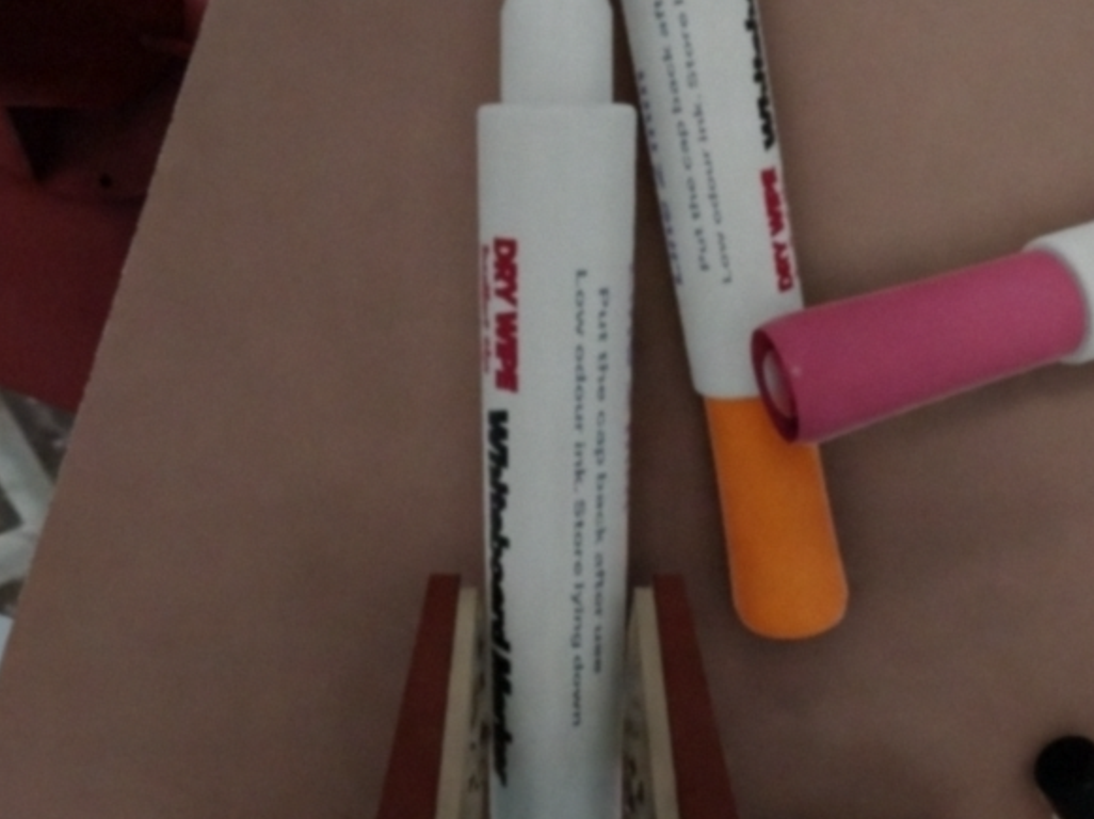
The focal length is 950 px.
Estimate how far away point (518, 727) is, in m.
0.11
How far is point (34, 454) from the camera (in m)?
0.96
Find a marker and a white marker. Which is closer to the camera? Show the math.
Marker: at (714, 130), depth ≈ 11.5 cm
White marker: at (582, 319), depth ≈ 9.5 cm
Compare the depths: 9.5 < 11.5
Answer: white marker
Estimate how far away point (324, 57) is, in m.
0.13
